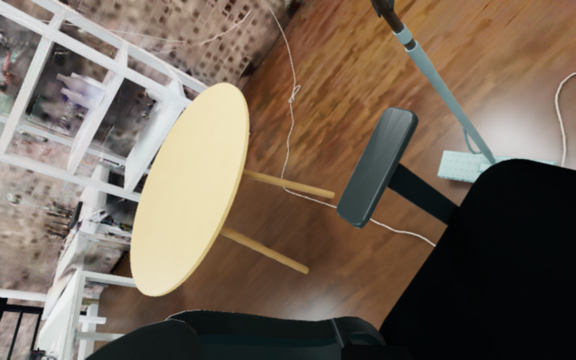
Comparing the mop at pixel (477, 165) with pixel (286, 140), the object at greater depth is pixel (286, 140).
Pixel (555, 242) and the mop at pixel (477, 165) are 0.69 meters apart.
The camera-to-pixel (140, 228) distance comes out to 1.77 meters.
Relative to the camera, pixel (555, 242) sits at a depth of 0.66 meters.
